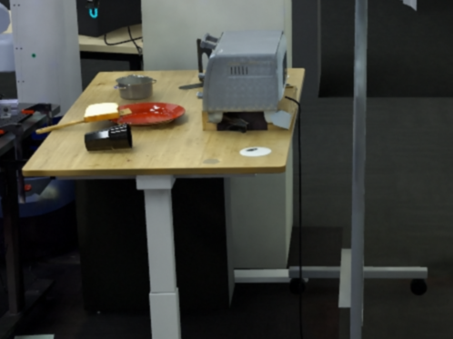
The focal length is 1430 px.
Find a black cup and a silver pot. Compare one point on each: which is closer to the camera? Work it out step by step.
Black cup: pixel (105, 141), depth ~ 417.6 cm
Silver pot: pixel (143, 90), depth ~ 476.9 cm
Compare the depths: 417.6 < 476.9
Answer: black cup
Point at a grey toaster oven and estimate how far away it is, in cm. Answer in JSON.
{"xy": [251, 59], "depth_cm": 425.6}
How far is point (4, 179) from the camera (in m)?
4.65
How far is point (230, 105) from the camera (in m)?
4.30
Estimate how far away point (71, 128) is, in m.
4.46
